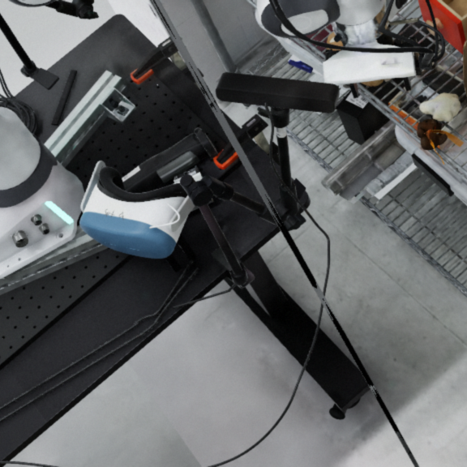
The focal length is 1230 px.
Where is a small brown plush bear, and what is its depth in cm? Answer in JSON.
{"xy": [427, 128], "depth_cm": 201.7}
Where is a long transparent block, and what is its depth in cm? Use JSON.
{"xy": [354, 169], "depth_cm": 271.2}
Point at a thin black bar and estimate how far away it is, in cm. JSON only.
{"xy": [62, 103], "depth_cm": 225.9}
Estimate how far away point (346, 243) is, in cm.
284.2
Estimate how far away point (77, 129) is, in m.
2.156
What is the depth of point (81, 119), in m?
2.164
